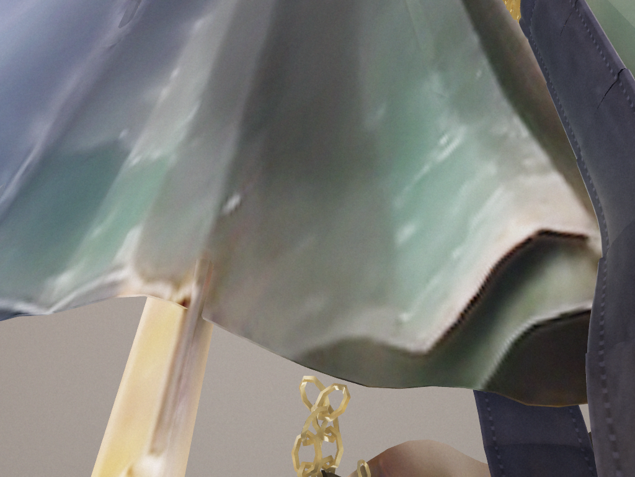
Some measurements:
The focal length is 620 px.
Say which is more distant from the camera: the surface at column 562, row 245 or the gold chain at column 313, row 472.
=> the surface at column 562, row 245
Say which is more distant from the camera: the surface at column 508, row 63 or the surface at column 279, row 179.
=> the surface at column 508, row 63
Say which is more distant from the camera: the surface at column 256, row 44 or the surface at column 630, row 258.
=> the surface at column 256, row 44
Say which is more distant from the camera: the surface at column 611, row 53 or the surface at column 6, row 147.
=> the surface at column 6, row 147
